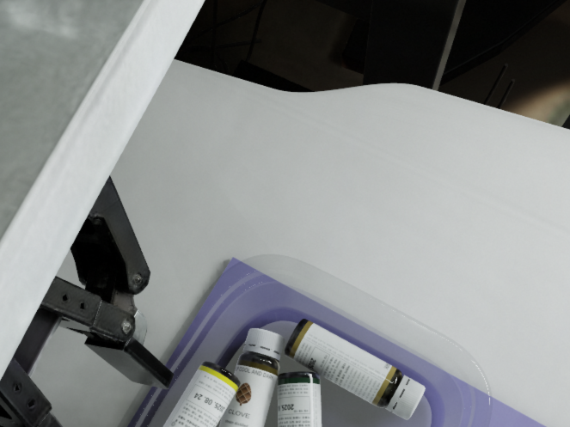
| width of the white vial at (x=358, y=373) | 2.3 centimetres |
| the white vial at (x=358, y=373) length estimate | 6.4 centimetres |
